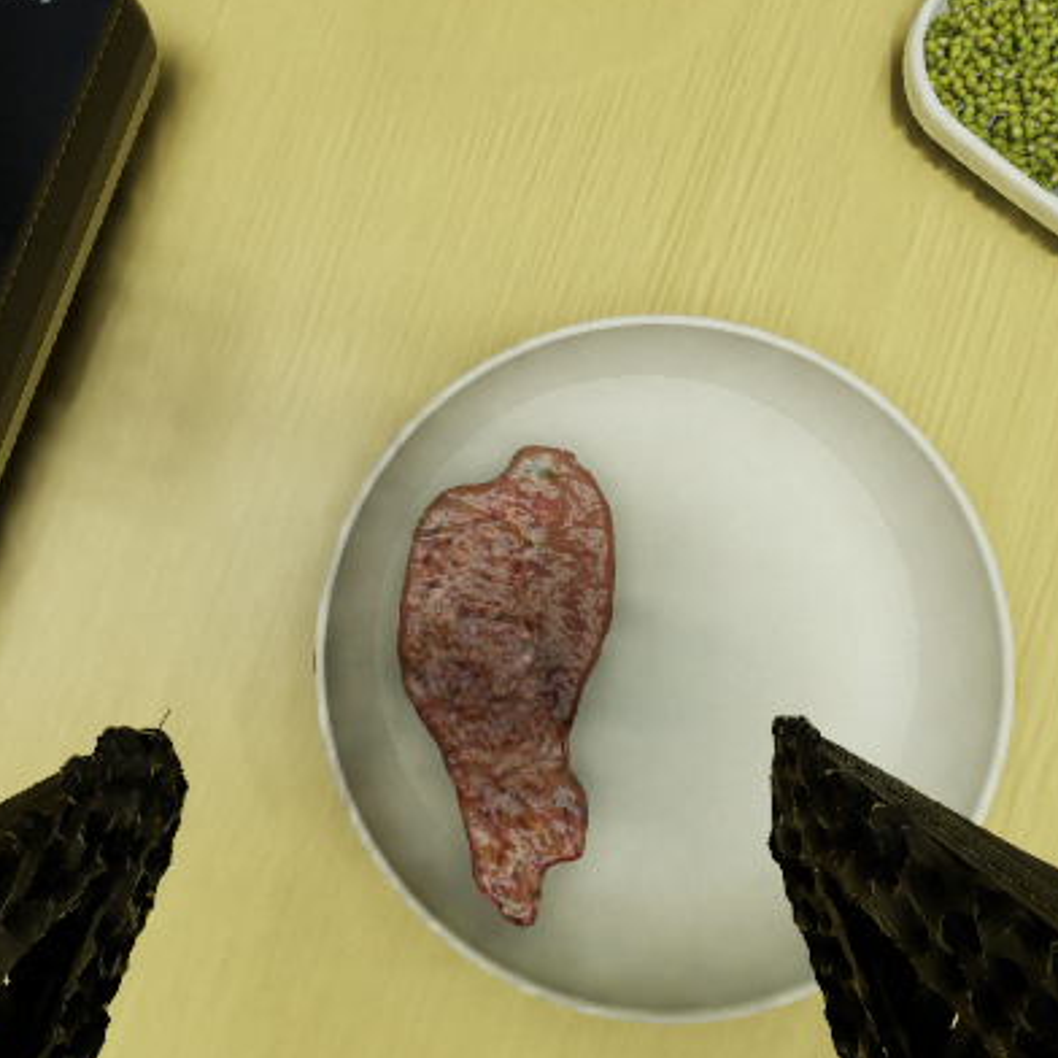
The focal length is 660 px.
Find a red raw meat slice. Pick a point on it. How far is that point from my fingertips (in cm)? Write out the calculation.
Where the fingertips would meet: at (469, 762), depth ≈ 9.4 cm
Red raw meat slice: at (500, 738), depth ≈ 21.2 cm
Ahead = object depth - fingertip depth = 21.2 - 9.4 = 11.8 cm
Right of the fingertips ≈ 0.6 cm
Down from the fingertips ≈ 4.3 cm
Distance = √(ahead² + right² + down²) = √(11.8² + 0.6² + 4.3²) = 12.6 cm
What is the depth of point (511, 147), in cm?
24.3
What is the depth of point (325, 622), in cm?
19.9
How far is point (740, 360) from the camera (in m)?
0.217
